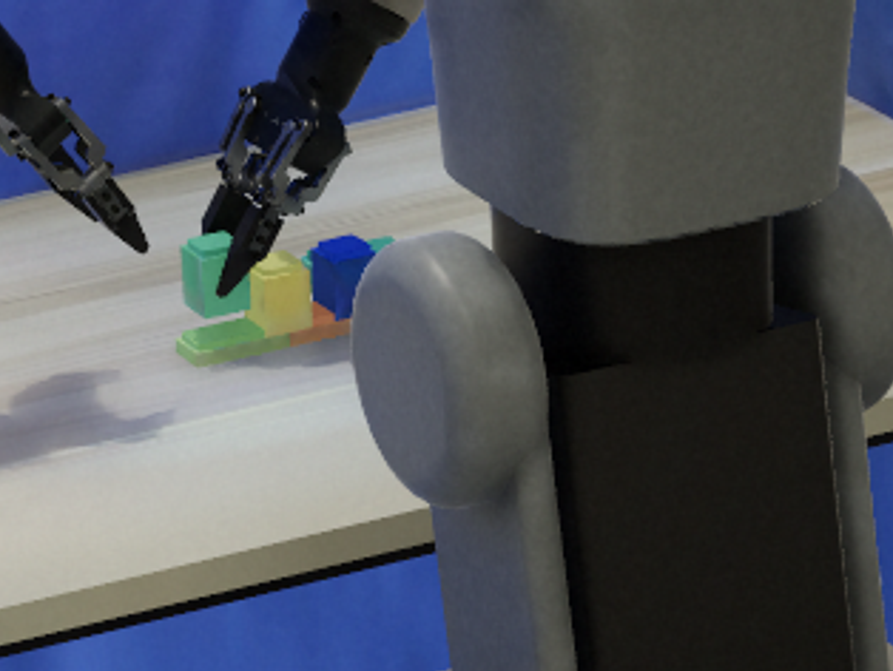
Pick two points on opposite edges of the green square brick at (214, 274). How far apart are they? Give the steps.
True span ≈ 5.0 cm
Edges: (212, 233), (217, 315)
Apparent span = √((217 - 212)² + (315 - 233)²) = 82 px
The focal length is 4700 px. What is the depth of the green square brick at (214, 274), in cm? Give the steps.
Distance from the camera = focal length · true span / apparent span = 4700 · 5.0 / 82 = 286.6 cm
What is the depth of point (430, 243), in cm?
240.5
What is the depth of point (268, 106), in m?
2.87
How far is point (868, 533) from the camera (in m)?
2.48
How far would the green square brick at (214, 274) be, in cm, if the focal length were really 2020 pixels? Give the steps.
Distance from the camera = focal length · true span / apparent span = 2020 · 5.0 / 82 = 123.2 cm
